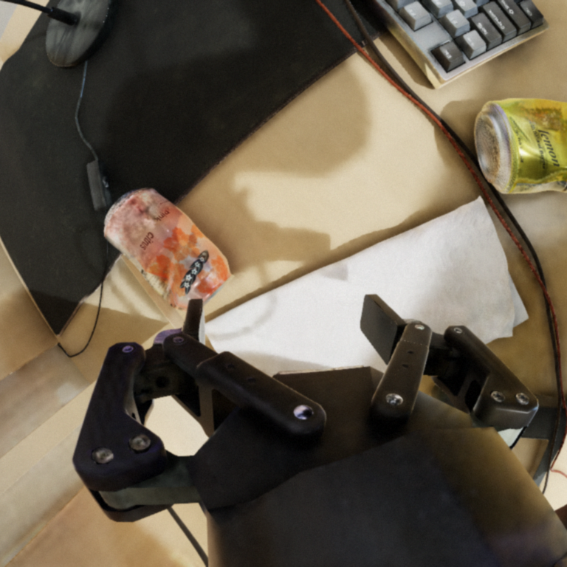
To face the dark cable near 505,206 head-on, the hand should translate 18.8 cm right and 6.2 cm up.
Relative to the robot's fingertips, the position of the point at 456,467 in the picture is lower.
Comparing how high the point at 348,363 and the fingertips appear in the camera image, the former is lower.
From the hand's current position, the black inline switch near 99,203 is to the left.
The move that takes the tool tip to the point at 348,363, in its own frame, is 7.8 cm right, 9.5 cm down and 6.3 cm forward.
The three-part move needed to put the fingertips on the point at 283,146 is 2.0 cm right, 8.9 cm up and 11.4 cm forward.
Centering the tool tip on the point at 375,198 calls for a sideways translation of 9.0 cm right.
